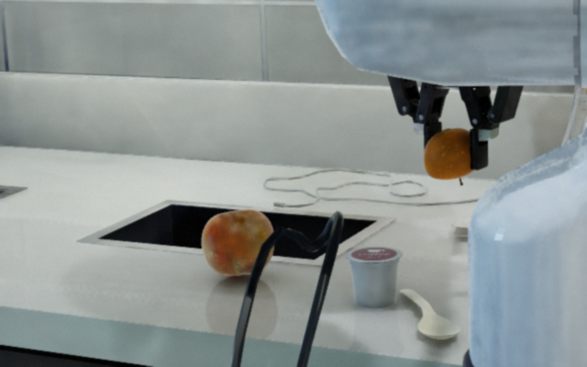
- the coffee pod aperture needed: 0.04 meters.
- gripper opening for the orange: 0.04 meters.
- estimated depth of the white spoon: 1.23 meters.
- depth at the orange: 1.30 meters.
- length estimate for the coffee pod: 0.06 meters.
